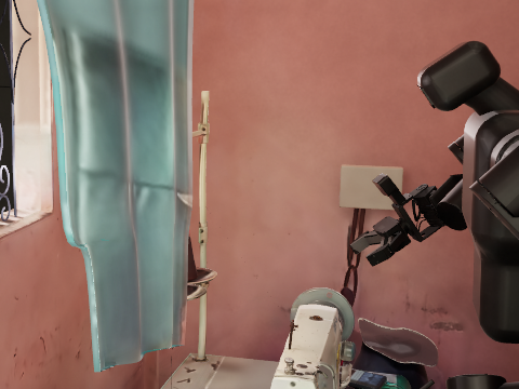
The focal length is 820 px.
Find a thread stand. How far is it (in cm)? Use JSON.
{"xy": [193, 292], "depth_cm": 170.5}
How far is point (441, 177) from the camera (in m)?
2.202
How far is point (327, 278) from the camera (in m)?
2.326
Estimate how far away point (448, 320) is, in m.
2.258
